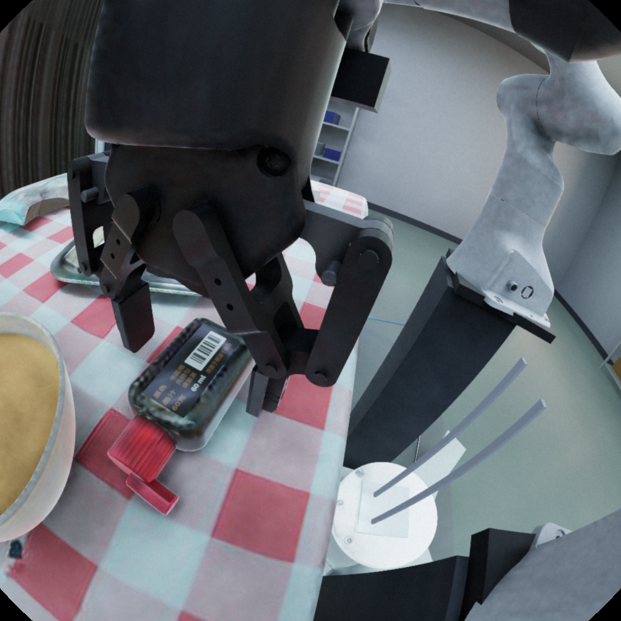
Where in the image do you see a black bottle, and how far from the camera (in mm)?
[204,392], 130 mm

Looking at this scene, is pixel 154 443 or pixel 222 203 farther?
pixel 154 443

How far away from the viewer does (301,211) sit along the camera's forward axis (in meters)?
0.07

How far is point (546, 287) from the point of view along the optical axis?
34.6 cm

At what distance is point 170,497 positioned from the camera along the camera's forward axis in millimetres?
96

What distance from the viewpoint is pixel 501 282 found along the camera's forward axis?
0.36 m

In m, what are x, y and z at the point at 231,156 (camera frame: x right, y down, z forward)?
(-0.021, -0.040, 0.066)

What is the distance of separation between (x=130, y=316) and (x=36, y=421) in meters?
0.07

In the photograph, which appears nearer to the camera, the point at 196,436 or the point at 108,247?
the point at 108,247

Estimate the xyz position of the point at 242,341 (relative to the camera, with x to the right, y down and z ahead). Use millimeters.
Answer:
(-40, 18, 164)

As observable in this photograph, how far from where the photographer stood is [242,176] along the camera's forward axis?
7.0 centimetres

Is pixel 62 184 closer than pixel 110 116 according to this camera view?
No

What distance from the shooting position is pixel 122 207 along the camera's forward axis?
0.07 metres

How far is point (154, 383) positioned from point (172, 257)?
0.227 feet

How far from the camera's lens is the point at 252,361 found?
0.17 meters

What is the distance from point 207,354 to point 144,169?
3.99 inches

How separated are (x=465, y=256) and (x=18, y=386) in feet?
1.67

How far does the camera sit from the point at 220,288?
3.34 inches
